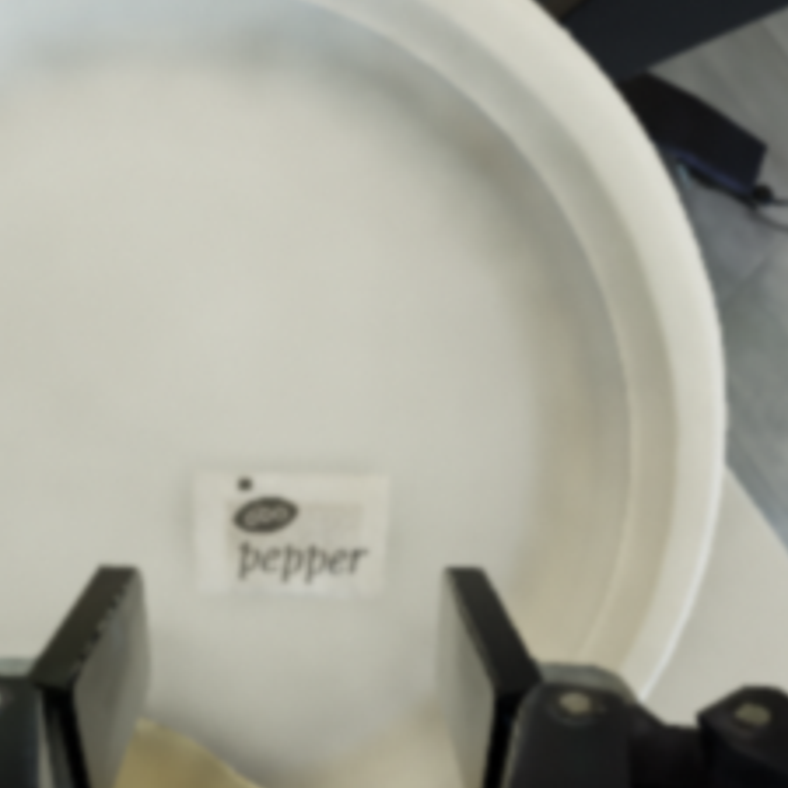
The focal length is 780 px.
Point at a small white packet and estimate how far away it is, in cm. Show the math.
Position in the image: (299, 558)
Edge pixels: (192, 532), (384, 537)
Size in pixels = sqrt((384 - 192)^2 + (537 - 532)^2) = 192 px
Actual size ≈ 3.8 cm
Depth = focal length * actual size / size in pixels = 780 * 3.8 / 192 = 15.4 cm
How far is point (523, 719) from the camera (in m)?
0.07
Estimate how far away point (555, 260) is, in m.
0.14
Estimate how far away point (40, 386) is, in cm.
14.7
